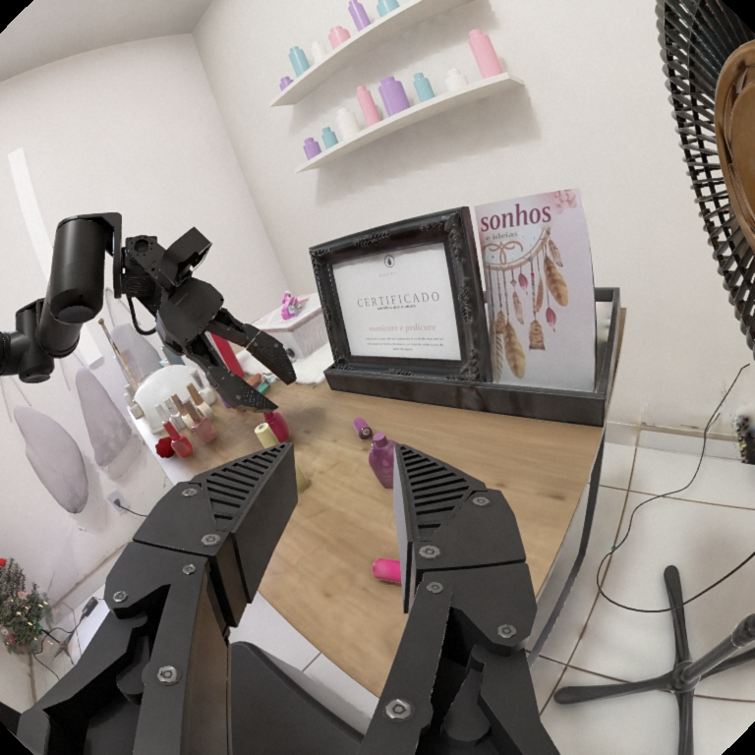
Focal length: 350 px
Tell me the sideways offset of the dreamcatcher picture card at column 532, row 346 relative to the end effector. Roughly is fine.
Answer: 18 centimeters right.
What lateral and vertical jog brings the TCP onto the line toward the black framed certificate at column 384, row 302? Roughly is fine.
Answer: 2 centimeters right, then 9 centimeters up.
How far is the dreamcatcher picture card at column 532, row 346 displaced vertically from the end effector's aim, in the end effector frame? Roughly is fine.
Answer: 4 centimeters up.
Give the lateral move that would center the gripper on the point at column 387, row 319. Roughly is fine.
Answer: 3 centimeters right.
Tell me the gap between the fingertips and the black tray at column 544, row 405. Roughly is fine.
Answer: About 26 centimeters.
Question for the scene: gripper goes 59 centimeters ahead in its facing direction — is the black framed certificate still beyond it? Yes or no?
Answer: No.
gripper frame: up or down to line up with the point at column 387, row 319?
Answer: Up.
